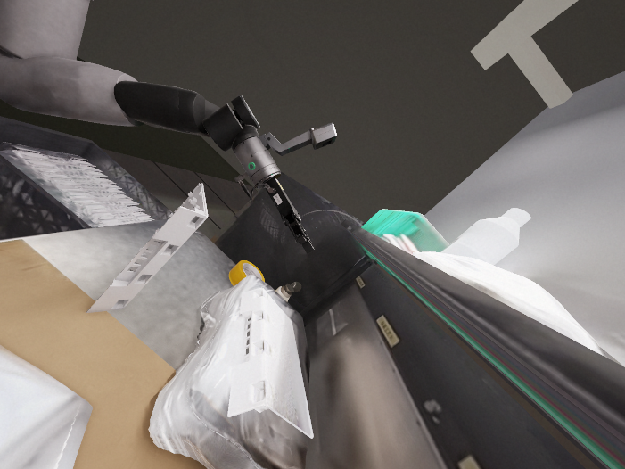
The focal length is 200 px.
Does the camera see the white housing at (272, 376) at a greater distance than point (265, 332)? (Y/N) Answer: N.
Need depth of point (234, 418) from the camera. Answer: 24.7 cm.
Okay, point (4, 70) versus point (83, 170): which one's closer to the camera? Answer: Point (4, 70).
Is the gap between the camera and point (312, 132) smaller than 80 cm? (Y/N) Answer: Y.
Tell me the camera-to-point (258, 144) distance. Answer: 34.5 cm.
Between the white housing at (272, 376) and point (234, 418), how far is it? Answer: 6.2 cm.
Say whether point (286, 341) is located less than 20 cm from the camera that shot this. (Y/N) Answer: N.
